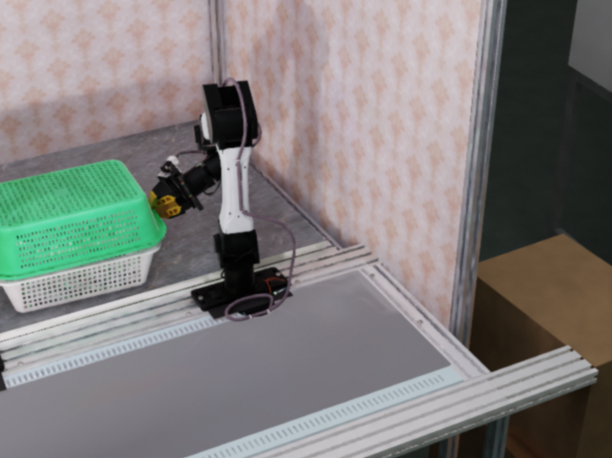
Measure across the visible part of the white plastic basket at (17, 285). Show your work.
Actual size ≈ 29.5 cm
Edges: (7, 294), (149, 265)
Size in pixels = sqrt((149 - 7)^2 + (294 - 265)^2) = 145 px
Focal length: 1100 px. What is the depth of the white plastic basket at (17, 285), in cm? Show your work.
Depth = focal length * actual size / size in pixels = 1100 * 29.5 / 145 = 223.8 cm
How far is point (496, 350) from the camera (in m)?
2.366
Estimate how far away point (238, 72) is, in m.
2.843
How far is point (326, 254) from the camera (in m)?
2.427
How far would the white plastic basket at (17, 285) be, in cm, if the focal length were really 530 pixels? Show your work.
Depth = focal length * actual size / size in pixels = 530 * 29.5 / 145 = 107.8 cm
